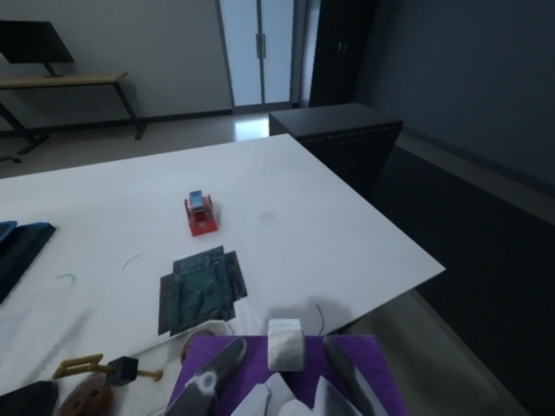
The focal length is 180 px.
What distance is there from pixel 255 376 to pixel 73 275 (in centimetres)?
46.6

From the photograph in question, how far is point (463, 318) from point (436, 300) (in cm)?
12.5

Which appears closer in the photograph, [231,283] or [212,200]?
[231,283]

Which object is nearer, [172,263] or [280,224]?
[172,263]

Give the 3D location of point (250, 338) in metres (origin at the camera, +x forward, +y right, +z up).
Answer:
(0.123, -0.019, -0.091)

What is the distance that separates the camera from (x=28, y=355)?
0.858ft

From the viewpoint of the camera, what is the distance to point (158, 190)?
54.7cm

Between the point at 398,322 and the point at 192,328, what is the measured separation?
109.9 centimetres

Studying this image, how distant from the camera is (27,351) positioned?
0.265 metres

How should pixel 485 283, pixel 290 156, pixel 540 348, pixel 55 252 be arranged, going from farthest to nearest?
pixel 485 283
pixel 540 348
pixel 290 156
pixel 55 252

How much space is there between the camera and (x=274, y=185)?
0.570 metres

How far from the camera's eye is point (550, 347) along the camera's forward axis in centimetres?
85.7

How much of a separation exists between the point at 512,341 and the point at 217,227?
1.520 metres

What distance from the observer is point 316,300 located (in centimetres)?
31.9

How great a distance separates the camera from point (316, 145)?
106.8cm

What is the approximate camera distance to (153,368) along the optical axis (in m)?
0.249

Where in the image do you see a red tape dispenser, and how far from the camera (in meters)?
(194, 203), 0.407 meters

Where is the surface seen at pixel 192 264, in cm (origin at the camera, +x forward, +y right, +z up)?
(36.7, -17.9, -11.9)
